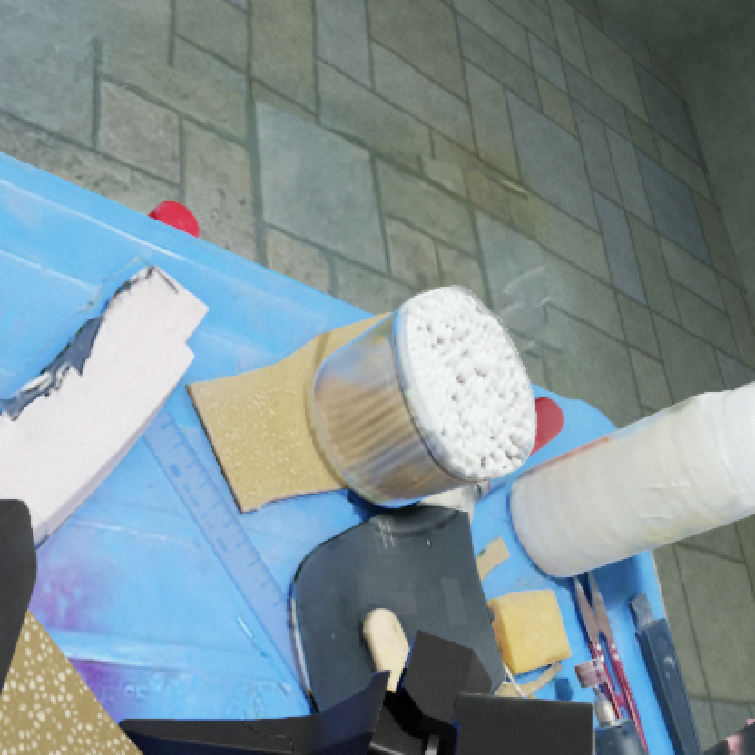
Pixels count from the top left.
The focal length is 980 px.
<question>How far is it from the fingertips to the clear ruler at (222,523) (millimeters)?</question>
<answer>My estimate: 321 millimeters.</answer>
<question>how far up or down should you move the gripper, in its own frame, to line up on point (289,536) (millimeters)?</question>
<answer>The up/down offset of point (289,536) from the tool axis, in the gripper's own frame, is 189 millimeters down.</answer>
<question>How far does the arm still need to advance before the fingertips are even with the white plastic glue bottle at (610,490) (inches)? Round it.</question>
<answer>Still 14 inches.</answer>
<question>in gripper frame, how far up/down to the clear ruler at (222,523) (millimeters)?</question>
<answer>The gripper's vertical error to the clear ruler at (222,523), expressed in its own frame, is 169 millimeters down.</answer>
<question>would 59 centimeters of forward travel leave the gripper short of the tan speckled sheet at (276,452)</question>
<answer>No</answer>
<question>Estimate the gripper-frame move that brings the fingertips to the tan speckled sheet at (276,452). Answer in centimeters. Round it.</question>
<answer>Go 5 centimeters to the left, 16 centimeters down and 31 centimeters forward.</answer>
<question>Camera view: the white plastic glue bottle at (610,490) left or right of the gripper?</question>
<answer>Right, judging by the image.</answer>
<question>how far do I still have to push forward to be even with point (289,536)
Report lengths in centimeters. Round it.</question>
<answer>28 centimeters from the fingertips.</answer>
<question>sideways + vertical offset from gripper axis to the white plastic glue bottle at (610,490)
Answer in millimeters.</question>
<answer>To line the gripper up with the white plastic glue bottle at (610,490) in its own frame, it should move 120 millimeters to the right and 212 millimeters down.</answer>
